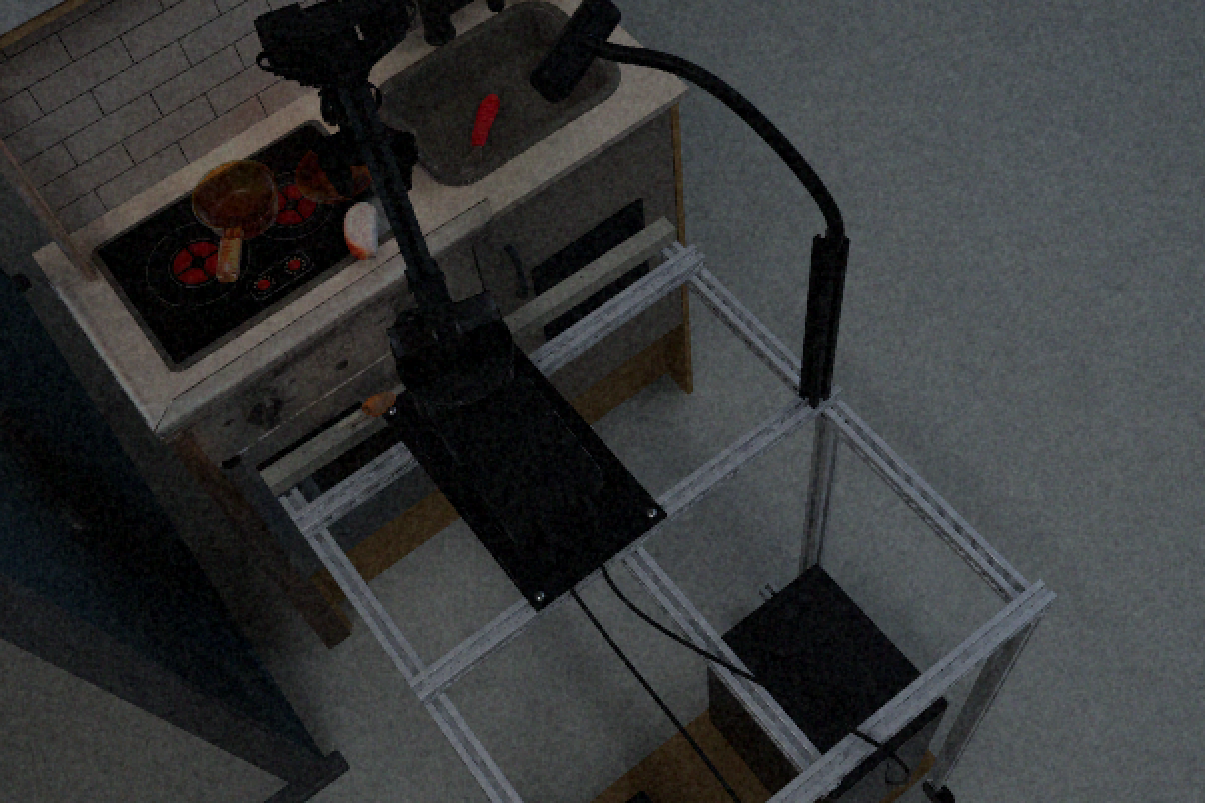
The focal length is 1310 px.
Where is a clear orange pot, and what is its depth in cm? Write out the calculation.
Location: (232, 216)
Opposite edges: (200, 220), (273, 220)
Size in pixels = 273 − 200 = 73 px
Actual size ≈ 7.2 cm
Depth = focal length × actual size ÷ size in pixels = 1310 × 7.2 ÷ 73 = 129.2 cm
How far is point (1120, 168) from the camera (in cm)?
208.5
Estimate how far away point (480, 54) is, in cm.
148.2
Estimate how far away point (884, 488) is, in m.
1.854
